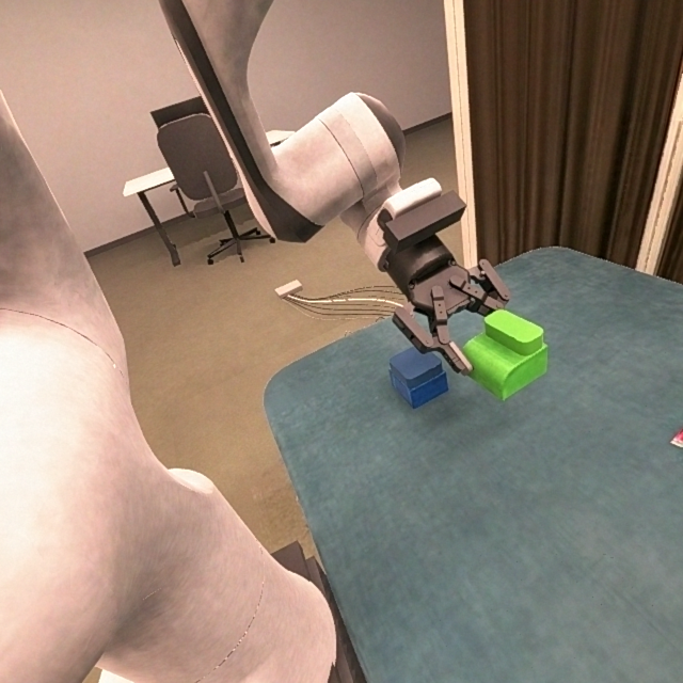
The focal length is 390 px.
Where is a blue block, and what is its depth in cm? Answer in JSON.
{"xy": [415, 372], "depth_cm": 54.6}
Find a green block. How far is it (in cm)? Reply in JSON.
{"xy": [492, 360], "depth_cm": 40.0}
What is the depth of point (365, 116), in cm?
38.4
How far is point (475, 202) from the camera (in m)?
1.155
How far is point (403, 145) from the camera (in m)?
0.428
